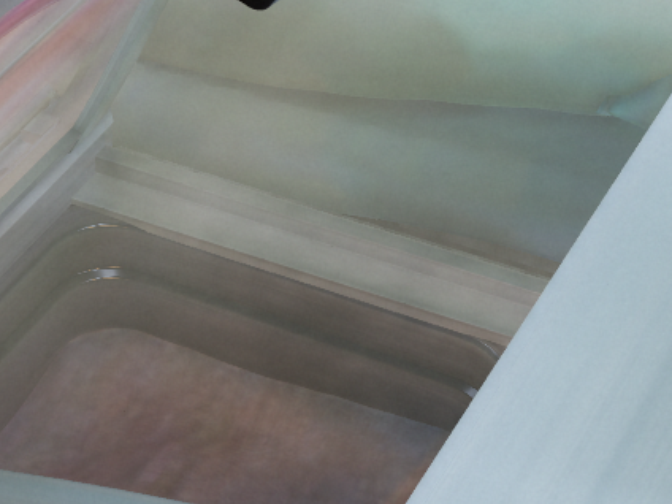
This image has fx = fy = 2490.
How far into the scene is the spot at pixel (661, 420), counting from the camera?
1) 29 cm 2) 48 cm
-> 2
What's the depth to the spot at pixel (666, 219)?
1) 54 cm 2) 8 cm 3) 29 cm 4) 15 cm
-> 1
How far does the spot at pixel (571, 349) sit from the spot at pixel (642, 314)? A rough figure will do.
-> 2 cm.
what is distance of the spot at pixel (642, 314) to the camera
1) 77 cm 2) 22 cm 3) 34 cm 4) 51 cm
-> 4
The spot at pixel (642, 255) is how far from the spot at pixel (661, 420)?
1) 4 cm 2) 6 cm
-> 2
